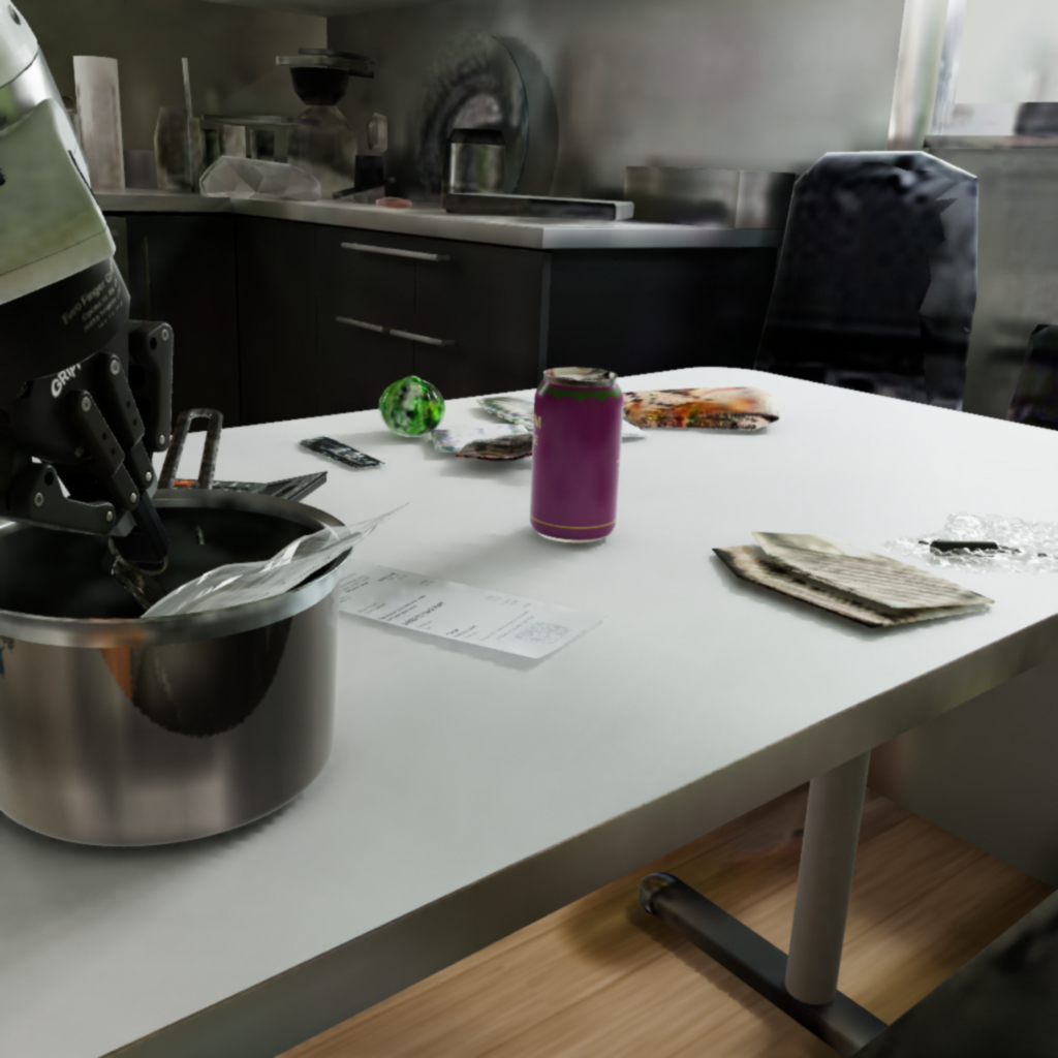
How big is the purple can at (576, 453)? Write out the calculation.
Physical size ≈ 13.3 cm
Edges: (573, 542), (580, 367)
Apparent size = √((580 - 573)² + (542 - 367)²) = 175 px
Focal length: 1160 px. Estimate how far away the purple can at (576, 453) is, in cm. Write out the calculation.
Depth = focal length × physical size / apparent size = 1160 × 13.3 / 175 = 88.2 cm
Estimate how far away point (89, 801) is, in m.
0.455
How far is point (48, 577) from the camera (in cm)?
55.5
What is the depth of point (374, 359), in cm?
238.9
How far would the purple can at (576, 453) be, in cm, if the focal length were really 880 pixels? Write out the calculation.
Depth = focal length × physical size / apparent size = 880 × 13.3 / 175 = 66.9 cm
